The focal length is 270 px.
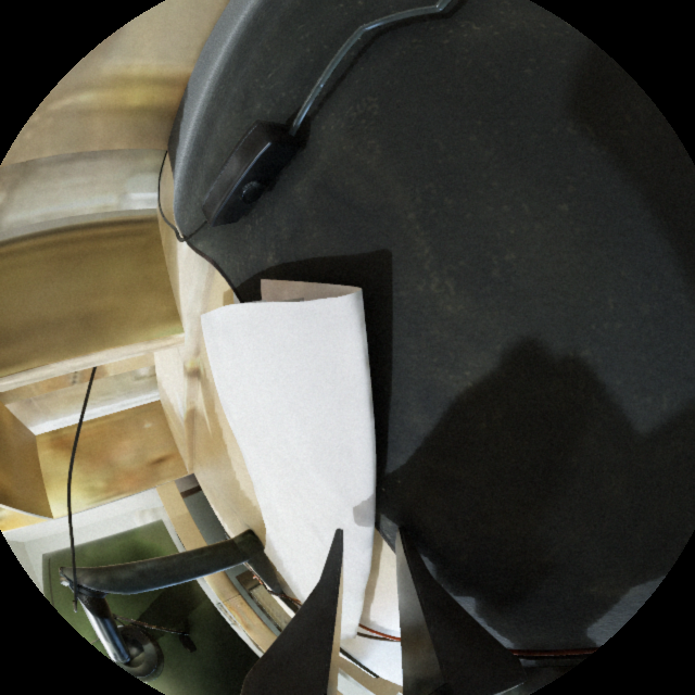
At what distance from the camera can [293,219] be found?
0.100 m

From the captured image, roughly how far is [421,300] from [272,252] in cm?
7.6

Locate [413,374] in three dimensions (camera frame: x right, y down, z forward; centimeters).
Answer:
(2.0, 0.8, 7.9)

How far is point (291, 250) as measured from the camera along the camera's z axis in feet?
0.346

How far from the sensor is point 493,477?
6.5cm

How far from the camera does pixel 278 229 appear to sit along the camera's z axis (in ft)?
0.354

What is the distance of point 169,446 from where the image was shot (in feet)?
1.993

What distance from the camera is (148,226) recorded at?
10.12 inches

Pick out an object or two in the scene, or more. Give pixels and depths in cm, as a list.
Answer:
- black inline switch (251, 159): 7.8 cm
- desk lamp cord (345, 46): 4.9 cm
- white folded sheet (316, 414): 9.3 cm

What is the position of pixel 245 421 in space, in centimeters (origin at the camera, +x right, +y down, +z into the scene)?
(-6.1, 4.4, 15.0)

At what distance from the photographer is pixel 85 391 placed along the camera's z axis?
0.466 m

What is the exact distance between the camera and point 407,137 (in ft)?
0.200

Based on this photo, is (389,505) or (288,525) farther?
(288,525)

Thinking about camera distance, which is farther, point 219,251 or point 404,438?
point 219,251

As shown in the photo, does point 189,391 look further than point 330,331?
Yes

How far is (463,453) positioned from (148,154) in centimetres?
46.4

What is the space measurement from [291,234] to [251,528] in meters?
0.378

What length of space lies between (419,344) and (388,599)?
17.7 cm
